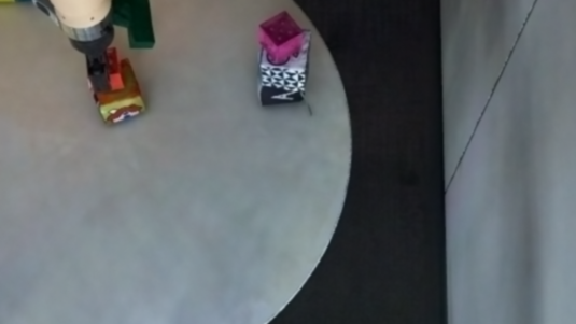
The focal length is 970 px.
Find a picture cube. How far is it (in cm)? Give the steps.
Location: (113, 107)
Edge pixels: (94, 101), (137, 83)
Size in pixels = √((137 − 94)² + (101 − 83)²) = 47 px
Real size ≈ 8.2 cm
Depth = focal length × real size / size in pixels = 970 × 8.2 / 47 = 169.2 cm
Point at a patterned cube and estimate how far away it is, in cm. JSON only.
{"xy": [286, 73], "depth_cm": 167.0}
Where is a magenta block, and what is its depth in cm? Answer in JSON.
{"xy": [278, 46], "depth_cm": 160.8}
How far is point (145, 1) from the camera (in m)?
1.552
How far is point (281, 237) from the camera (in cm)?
171.5
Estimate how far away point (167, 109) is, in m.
1.803
